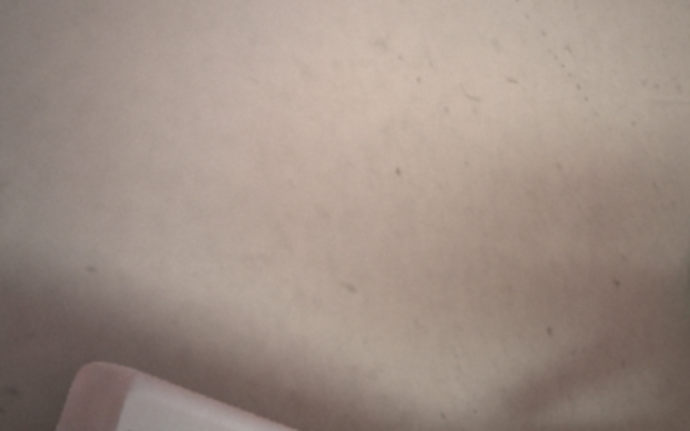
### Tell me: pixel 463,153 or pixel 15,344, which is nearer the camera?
pixel 15,344

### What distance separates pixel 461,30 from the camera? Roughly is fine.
34 cm

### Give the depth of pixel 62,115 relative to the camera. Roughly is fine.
27 cm

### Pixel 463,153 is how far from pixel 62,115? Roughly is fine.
12 cm

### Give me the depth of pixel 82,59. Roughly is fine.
27 cm

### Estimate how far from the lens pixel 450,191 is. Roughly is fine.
32 cm

